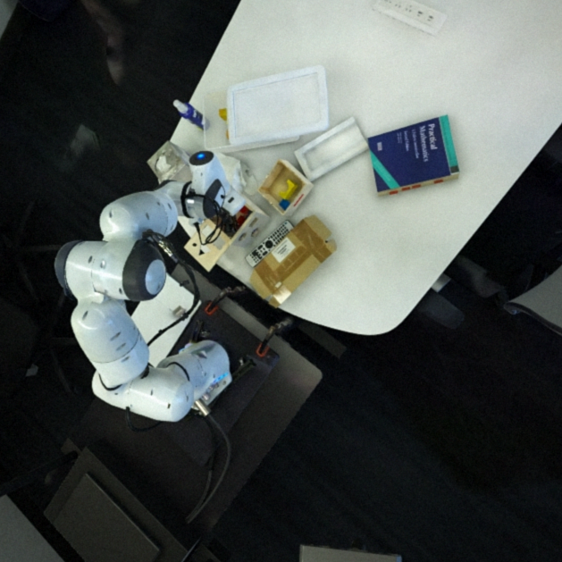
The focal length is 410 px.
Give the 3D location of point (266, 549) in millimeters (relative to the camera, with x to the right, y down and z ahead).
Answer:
(-77, 1446, 2222)

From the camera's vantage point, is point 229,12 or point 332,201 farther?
point 229,12

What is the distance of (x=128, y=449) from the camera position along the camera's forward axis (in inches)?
56.58

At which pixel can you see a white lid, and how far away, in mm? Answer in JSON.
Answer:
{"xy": [321, 152], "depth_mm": 1370}

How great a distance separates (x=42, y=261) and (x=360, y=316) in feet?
7.624

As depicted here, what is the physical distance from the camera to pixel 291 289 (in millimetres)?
1339

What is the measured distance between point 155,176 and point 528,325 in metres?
2.136

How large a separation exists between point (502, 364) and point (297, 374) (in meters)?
1.152

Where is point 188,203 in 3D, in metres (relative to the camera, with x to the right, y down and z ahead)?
(-0.247, -0.207, 1.092)

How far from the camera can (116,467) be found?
1.383 m

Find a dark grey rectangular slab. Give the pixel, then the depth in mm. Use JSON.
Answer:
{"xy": [89, 521], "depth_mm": 1351}

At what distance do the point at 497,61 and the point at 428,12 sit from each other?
0.873ft

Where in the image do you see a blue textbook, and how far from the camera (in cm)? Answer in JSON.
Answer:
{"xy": [405, 146], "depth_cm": 125.8}

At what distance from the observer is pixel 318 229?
1.327m

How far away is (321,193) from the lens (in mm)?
1384

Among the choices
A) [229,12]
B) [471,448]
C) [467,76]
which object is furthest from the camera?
[229,12]

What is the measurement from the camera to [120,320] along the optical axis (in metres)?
0.785

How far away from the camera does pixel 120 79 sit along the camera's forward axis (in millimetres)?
2553

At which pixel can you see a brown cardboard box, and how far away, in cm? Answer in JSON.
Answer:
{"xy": [297, 257], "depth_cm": 133.8}

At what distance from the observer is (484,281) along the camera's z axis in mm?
1469

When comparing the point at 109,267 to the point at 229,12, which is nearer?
the point at 109,267
